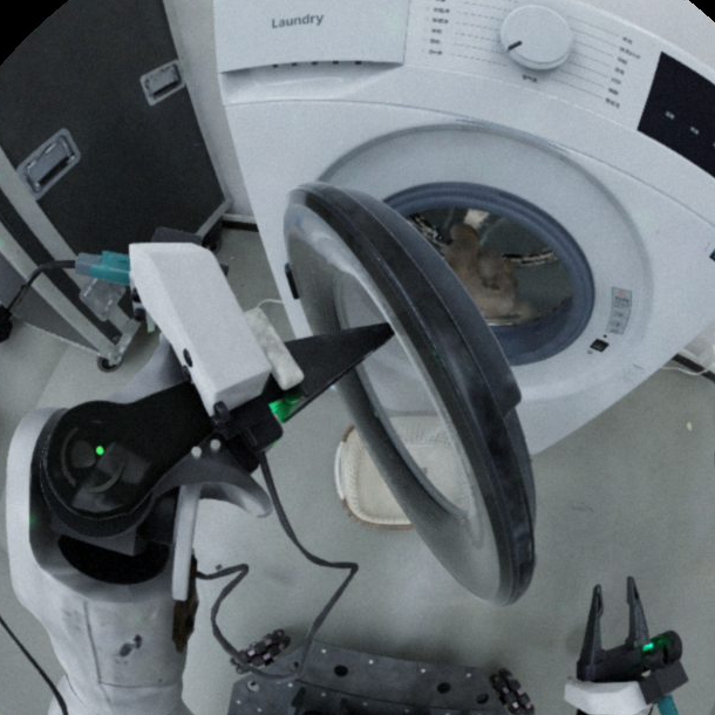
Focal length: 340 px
Of the two, the washer knob seen at (536, 40) and the washer drawer seen at (279, 18), which one is farther back?
(1) the washer drawer (2) the washer knob
Answer:
1
Of the two, the surface at (281, 140) and the open washing machine door seen at (450, 366), which one is farther back?
(1) the surface at (281, 140) (2) the open washing machine door seen at (450, 366)
Answer:
1
Of the two, the surface at (45, 537) and the surface at (106, 158), which one is farther back?
(1) the surface at (106, 158) (2) the surface at (45, 537)
Answer:
1
Of the two, the surface at (136, 434) and the surface at (556, 481), which one is farther back?
(1) the surface at (136, 434) (2) the surface at (556, 481)
Answer:
2
What's the depth of the surface at (665, 586) in this frame?
(1) 20.9 in (2) 37.9 in (3) 11.6 in (4) 68.6 in
Answer:
1
Looking at this photo, what's the depth of the surface at (99, 142)?
(1) 22.0 in (2) 10.9 in (3) 2.7 in (4) 5.4 in
Answer:
1
Say how far the washer drawer seen at (279, 18) is from the open washing machine door seen at (450, 366).
(1) 20.5 in (2) 31.3 in (3) 13.5 in
Answer:
3
